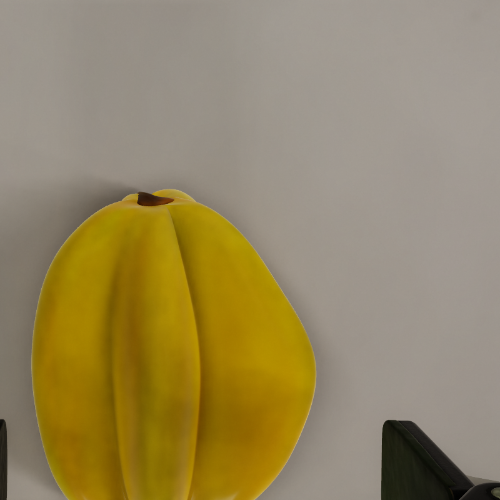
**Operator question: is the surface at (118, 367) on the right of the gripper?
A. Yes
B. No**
B

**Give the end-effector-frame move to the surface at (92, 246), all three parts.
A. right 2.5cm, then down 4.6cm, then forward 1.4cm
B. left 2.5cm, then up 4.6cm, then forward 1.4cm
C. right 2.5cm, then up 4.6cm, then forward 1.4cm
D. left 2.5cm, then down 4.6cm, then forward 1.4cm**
B

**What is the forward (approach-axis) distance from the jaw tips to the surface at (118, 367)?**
0.8cm

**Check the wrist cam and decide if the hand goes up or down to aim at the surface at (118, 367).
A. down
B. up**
B

